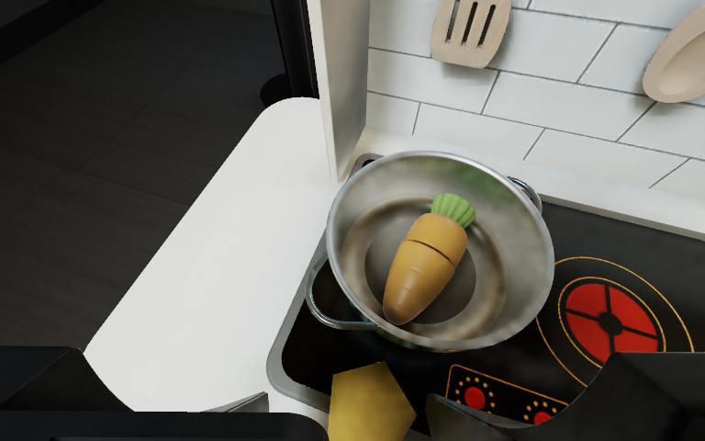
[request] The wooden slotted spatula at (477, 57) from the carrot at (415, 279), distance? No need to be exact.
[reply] 6 inches
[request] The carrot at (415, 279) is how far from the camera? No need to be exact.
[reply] 7 inches
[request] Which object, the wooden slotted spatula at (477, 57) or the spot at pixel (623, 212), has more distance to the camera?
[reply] the spot at pixel (623, 212)
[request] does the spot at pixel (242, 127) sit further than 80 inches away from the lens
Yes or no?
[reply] no
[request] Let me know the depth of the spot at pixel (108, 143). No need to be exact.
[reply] 42 inches
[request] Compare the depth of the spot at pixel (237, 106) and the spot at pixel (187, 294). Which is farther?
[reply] the spot at pixel (237, 106)
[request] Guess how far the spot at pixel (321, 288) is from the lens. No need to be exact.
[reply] 8 inches
